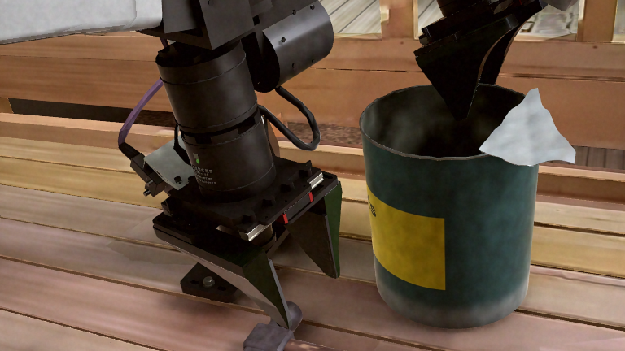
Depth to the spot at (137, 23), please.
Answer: Roughly 13.5 in from the viewpoint.
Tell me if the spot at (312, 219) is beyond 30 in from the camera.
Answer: Nope
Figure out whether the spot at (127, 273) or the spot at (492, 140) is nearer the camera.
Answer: Going with the spot at (492, 140).
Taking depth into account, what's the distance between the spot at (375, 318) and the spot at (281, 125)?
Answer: ~11.9 in
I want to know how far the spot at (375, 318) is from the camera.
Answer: Maybe 26.4 in.
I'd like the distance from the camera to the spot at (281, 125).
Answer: Its depth is about 17.7 in.
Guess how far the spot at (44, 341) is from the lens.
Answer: 27.5 in.
